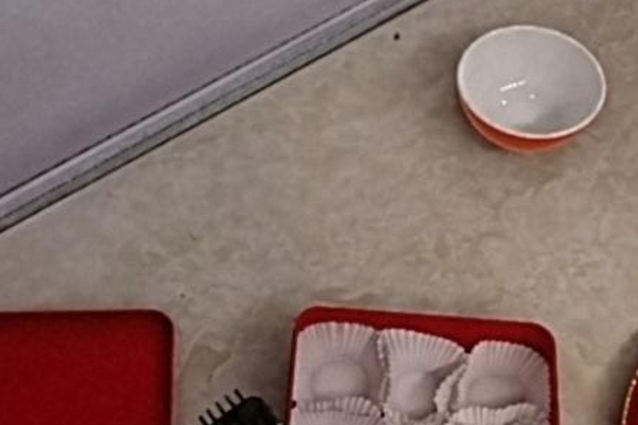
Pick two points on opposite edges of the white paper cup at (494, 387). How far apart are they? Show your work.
True size ≈ 7.3 cm
Edges: (446, 378), (550, 399)
Apparent size = sqrt((550 - 446)^2 + (399 - 378)^2) = 106 px
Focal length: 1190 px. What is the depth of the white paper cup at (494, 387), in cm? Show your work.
Distance = focal length * true size / apparent size = 1190 * 7.3 / 106 = 82.0 cm
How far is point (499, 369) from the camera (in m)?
0.875
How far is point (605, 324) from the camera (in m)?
0.903
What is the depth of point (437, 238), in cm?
94.9
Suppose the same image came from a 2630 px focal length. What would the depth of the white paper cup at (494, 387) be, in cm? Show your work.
Distance = focal length * true size / apparent size = 2630 * 7.3 / 106 = 181.1 cm
